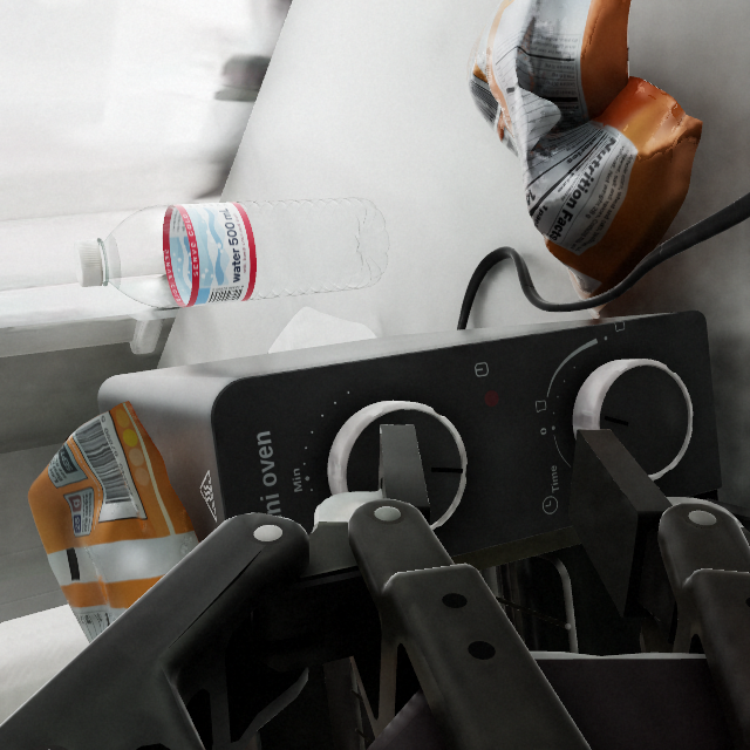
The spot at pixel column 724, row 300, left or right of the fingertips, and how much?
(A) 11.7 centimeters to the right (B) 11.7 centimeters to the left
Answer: A
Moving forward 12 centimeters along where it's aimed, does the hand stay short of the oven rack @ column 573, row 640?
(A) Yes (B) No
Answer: B
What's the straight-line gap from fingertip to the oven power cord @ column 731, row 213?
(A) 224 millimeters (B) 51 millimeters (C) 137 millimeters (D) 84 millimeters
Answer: C
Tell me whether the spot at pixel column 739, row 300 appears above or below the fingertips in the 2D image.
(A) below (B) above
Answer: B
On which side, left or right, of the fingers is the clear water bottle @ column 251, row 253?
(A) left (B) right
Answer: A
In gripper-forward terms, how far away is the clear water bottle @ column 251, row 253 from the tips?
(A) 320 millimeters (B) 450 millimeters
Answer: A
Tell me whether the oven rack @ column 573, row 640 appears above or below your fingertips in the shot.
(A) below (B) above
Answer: A
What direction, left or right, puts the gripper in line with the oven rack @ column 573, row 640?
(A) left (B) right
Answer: B
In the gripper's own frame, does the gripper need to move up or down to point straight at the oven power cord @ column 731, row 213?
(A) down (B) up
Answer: B
